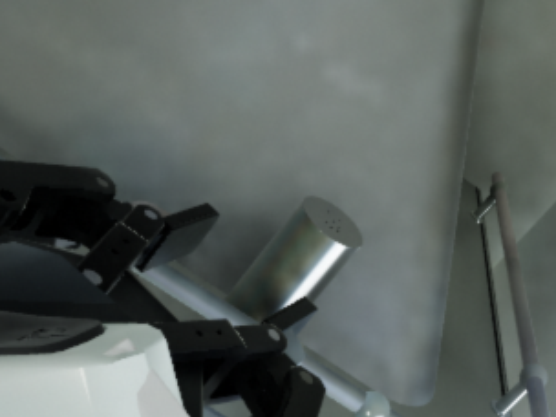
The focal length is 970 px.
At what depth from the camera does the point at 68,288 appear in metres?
0.236

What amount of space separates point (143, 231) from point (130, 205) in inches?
0.91

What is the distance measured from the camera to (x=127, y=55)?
46.8cm

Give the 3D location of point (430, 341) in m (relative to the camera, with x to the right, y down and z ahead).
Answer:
(0.081, 0.070, 0.506)

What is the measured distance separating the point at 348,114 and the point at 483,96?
1.236ft

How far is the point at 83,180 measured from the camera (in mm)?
325

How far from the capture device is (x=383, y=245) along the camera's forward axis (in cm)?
49.0

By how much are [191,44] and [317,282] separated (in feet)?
0.453

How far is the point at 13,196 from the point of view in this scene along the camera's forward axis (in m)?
0.296

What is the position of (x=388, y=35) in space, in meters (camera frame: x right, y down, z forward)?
(0.056, -0.087, 0.486)

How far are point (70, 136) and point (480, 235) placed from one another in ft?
1.332

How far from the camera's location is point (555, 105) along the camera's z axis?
0.824 meters

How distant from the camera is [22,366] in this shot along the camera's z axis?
0.154 metres

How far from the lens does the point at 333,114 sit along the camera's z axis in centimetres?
48.3

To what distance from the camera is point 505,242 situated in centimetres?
69.4

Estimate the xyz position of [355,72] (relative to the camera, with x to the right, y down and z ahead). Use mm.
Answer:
(39, -68, 484)

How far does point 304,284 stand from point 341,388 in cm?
4.7
